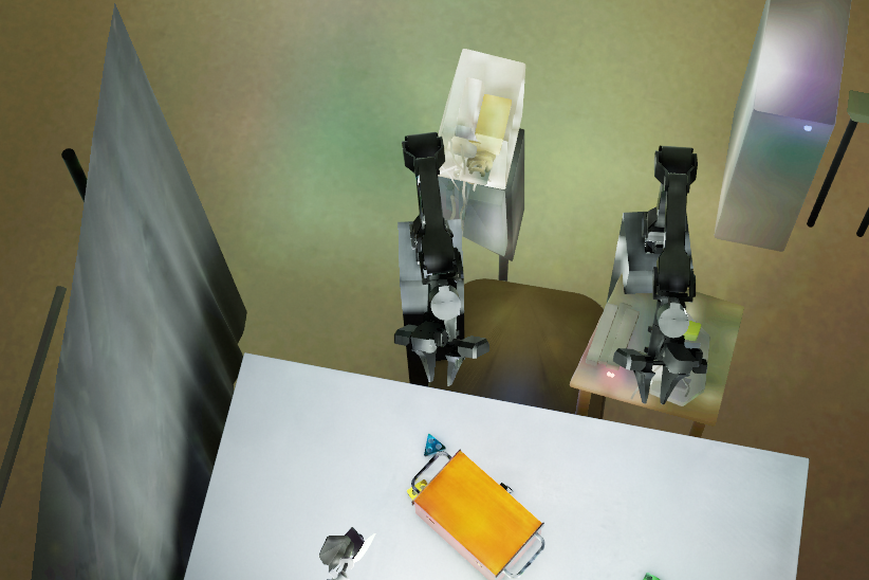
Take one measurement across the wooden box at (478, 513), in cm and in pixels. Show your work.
Physical span ~ 16.2 cm
Edges: (450, 545), (505, 484)
Span in the image = sqrt((505 - 450)**2 + (545 - 484)**2) = 82 px
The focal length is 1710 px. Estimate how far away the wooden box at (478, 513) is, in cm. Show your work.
Depth = focal length * physical span / span in the image = 1710 * 16.2 / 82 = 337.8 cm
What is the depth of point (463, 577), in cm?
340.6
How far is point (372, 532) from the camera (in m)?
3.451
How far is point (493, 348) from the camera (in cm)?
418.3
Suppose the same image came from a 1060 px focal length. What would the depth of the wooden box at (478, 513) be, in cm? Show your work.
Depth = focal length * physical span / span in the image = 1060 * 16.2 / 82 = 209.4 cm
